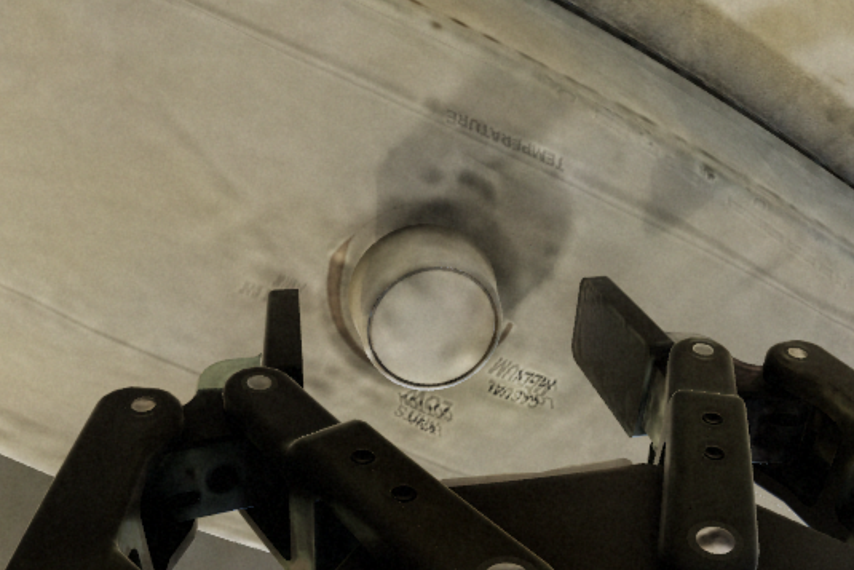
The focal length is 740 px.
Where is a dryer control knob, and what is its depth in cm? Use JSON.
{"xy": [415, 292], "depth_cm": 16.7}
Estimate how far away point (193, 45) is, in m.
0.17
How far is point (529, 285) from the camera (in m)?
0.19
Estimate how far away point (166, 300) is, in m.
0.18
